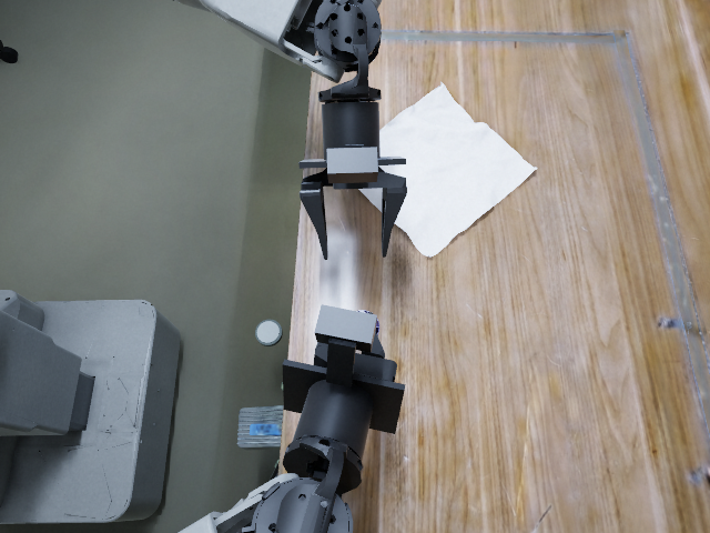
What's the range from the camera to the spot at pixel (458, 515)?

About 56.4 centimeters

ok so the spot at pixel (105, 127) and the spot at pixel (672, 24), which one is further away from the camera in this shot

The spot at pixel (105, 127)

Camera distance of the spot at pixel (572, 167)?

About 72.8 centimeters

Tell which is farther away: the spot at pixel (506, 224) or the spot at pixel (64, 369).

The spot at pixel (64, 369)

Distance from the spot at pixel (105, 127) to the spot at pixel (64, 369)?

About 103.9 centimeters

